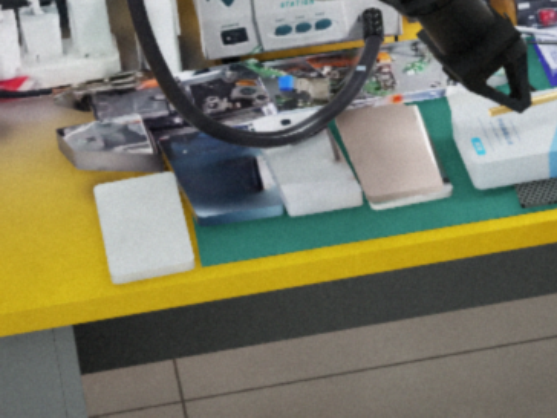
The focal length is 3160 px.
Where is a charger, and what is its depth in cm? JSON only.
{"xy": [80, 8], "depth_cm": 302.8}
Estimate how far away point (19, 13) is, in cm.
304.8
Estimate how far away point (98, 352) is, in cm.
349.8
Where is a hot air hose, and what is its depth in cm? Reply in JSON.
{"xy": [182, 103], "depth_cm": 282.8}
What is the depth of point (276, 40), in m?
3.032
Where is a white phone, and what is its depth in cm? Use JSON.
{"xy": [164, 247], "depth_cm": 280.4}
